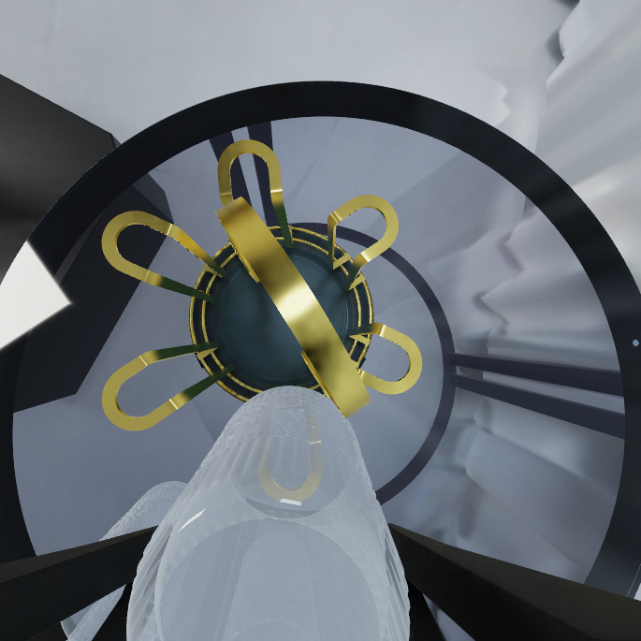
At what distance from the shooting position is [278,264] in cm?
8.7

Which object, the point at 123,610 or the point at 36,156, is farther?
the point at 36,156

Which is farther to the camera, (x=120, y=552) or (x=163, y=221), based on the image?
(x=163, y=221)

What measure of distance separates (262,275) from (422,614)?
4.05 inches

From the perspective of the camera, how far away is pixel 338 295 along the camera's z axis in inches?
11.89

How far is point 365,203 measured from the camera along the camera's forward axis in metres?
0.146

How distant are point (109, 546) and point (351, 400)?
2.97 inches

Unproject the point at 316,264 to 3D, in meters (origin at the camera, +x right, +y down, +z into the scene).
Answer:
(-0.005, -0.062, 0.300)

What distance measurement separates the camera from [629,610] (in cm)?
3.7

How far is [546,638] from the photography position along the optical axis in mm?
35

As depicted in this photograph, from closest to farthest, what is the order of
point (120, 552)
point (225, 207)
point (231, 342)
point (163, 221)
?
1. point (120, 552)
2. point (225, 207)
3. point (163, 221)
4. point (231, 342)

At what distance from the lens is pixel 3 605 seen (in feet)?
0.133

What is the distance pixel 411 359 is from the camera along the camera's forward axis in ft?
0.478

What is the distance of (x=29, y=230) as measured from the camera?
0.444m

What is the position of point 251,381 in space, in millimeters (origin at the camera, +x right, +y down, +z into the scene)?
(-73, 63, 283)

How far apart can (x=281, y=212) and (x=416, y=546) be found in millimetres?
162
